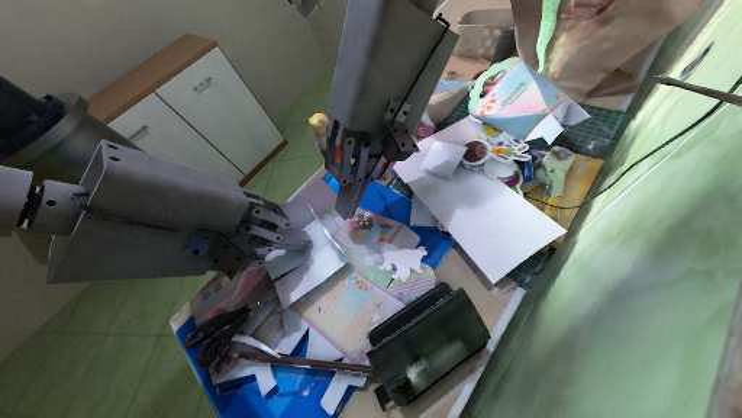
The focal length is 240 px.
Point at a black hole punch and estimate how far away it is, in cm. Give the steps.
Pixel: (409, 346)
Edge pixels: (378, 376), (475, 307)
Apparent size = sqrt((475 - 378)**2 + (376 - 307)**2) = 119 px
True size ~ 9.9 cm
Distance = focal length * true size / apparent size = 240 * 9.9 / 119 = 20.0 cm
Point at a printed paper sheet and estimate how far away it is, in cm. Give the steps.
Pixel: (373, 228)
Edge pixels: (359, 253), (376, 213)
Apparent size = sqrt((376 - 359)**2 + (253 - 213)**2) = 43 px
True size ~ 6.3 cm
Distance = focal length * true size / apparent size = 240 * 6.3 / 43 = 35.2 cm
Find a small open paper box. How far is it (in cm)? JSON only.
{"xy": [312, 275], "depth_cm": 29.9}
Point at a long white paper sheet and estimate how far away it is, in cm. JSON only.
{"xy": [499, 222], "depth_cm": 27.5}
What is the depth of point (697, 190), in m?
0.112
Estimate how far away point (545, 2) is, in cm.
33.1
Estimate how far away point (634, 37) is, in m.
0.306
